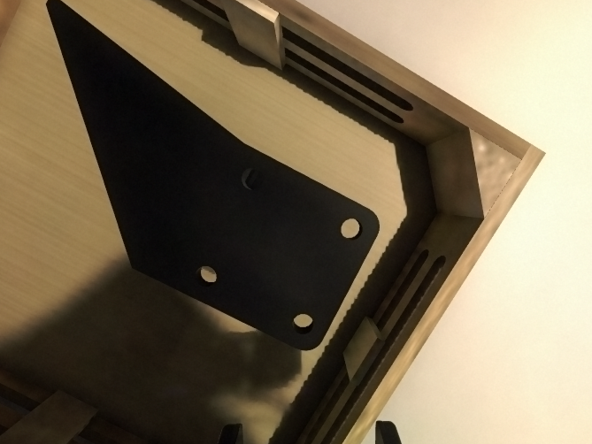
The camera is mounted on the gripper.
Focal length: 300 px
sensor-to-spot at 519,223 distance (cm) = 19
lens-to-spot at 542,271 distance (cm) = 19
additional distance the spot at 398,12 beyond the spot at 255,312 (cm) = 8
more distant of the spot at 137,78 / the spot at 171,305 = spot at 171,305
